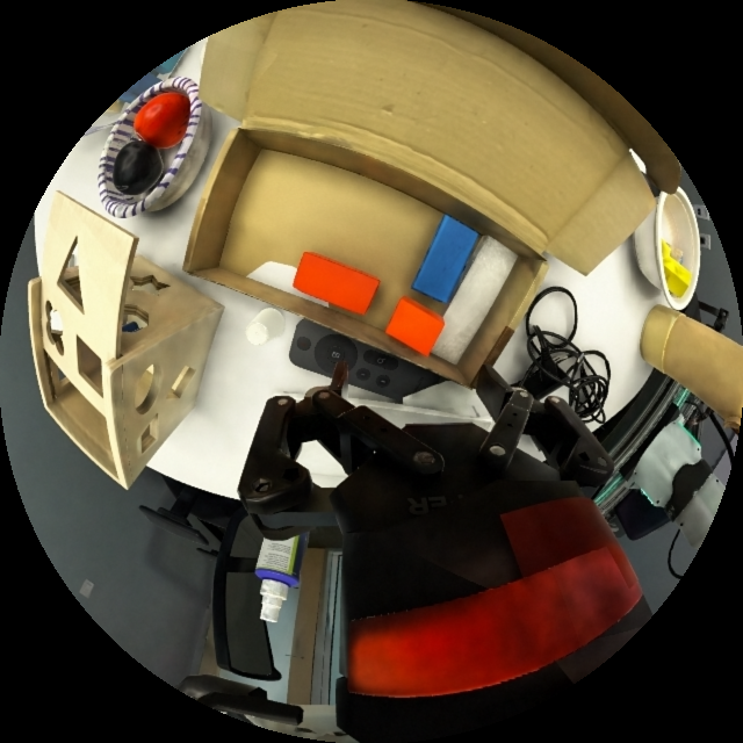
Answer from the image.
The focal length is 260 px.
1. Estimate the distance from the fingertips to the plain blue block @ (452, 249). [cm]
It's 9.1 cm.
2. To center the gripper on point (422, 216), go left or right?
Pretty sure it's right.
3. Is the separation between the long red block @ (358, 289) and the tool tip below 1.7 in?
No.
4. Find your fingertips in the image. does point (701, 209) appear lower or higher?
In the image, point (701, 209) appears higher than the fingertips.
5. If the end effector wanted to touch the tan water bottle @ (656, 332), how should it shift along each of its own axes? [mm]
Go 358 mm right, 39 mm up and 34 mm forward.
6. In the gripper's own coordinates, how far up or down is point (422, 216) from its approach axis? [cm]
In the end effector's frame, the vertical correction needed to align with point (422, 216) is 10.8 cm up.
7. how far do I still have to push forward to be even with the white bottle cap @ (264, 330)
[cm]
That'd be 2.9 cm.
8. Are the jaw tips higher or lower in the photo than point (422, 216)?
The jaw tips are lower in the photo.
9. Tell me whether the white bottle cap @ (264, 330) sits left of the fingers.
Yes.
